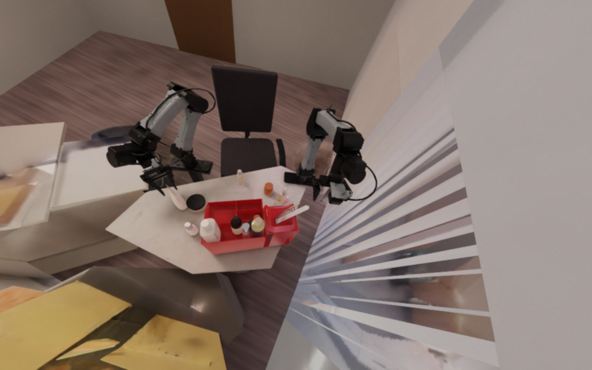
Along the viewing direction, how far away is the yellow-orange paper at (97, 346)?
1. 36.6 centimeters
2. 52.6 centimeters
2
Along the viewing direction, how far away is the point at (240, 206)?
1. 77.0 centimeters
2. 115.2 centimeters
1
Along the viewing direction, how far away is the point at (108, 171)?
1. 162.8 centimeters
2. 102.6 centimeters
2
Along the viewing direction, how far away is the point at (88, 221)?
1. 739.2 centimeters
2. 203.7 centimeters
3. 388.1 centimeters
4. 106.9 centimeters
4
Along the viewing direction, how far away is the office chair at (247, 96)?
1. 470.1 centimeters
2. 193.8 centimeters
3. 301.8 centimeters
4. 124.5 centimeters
4
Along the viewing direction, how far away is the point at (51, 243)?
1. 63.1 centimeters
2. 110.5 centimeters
2
